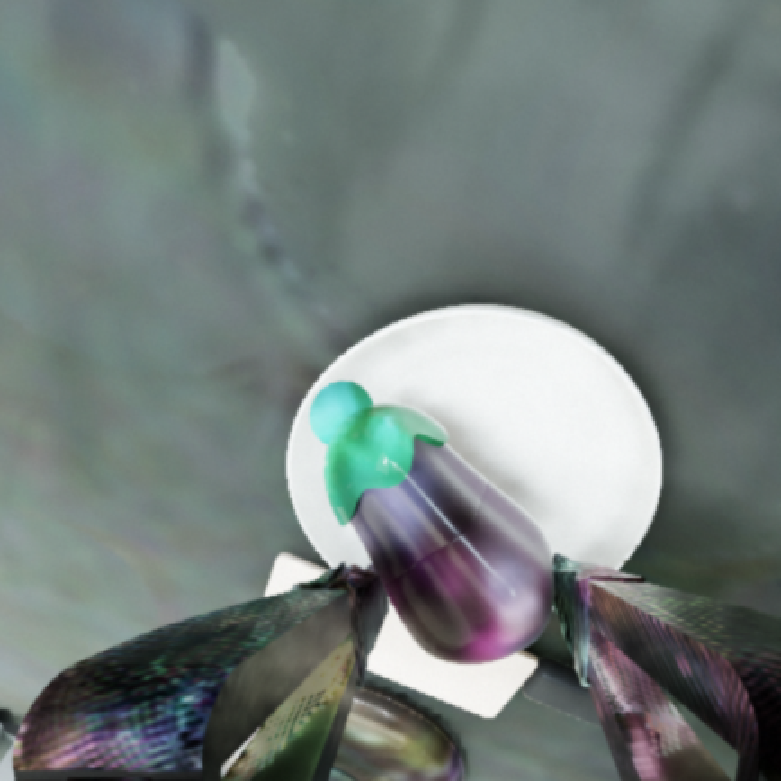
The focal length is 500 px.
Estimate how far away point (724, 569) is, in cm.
15.7
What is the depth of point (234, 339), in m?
0.135
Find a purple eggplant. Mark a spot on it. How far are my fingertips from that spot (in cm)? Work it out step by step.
Where the fingertips would meet: at (469, 571), depth ≈ 13.2 cm
Purple eggplant: at (402, 513), depth ≈ 10.7 cm
Ahead = object depth - fingertip depth = 10.7 - 13.2 = -2.5 cm
Right of the fingertips ≈ -1.5 cm
Down from the fingertips ≈ -1.9 cm
Total distance = sqrt(ahead^2 + right^2 + down^2) = sqrt((-2.5)^2 + (-1.5)^2 + (-1.9)^2) = 3.5 cm
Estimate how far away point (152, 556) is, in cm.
18.0
